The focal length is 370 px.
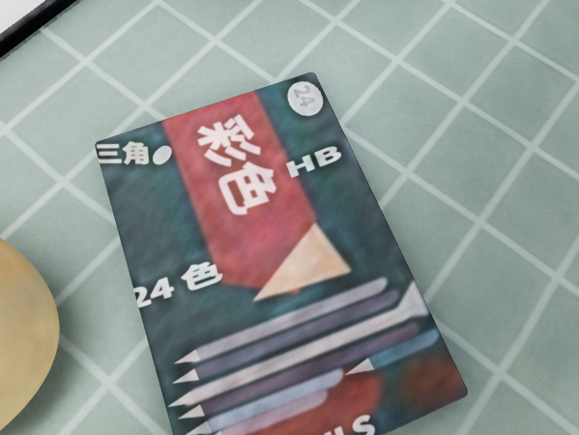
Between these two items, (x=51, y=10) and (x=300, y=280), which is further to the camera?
(x=51, y=10)

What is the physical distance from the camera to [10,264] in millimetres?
106

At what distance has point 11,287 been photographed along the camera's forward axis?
0.102m

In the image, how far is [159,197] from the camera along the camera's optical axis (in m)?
0.138

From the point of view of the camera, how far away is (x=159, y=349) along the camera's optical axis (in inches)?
4.60

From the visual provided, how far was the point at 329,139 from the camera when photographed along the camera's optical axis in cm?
14.8

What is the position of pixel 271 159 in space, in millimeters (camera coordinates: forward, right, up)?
(145, -7, 21)

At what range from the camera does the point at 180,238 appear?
0.132m

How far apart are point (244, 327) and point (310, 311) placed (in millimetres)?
23

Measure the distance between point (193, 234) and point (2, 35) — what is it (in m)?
0.135

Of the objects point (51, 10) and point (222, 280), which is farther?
point (51, 10)

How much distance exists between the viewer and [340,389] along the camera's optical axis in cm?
11.3

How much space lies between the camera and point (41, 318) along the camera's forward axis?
10.9 cm

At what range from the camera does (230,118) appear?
152 millimetres

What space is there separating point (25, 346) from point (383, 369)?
0.351 ft

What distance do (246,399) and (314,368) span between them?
0.94 inches

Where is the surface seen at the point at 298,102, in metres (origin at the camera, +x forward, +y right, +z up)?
(0.155, 0.003, 0.044)

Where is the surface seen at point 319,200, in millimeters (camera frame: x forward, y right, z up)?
(138, 11, 5)

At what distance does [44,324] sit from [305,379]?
0.083m
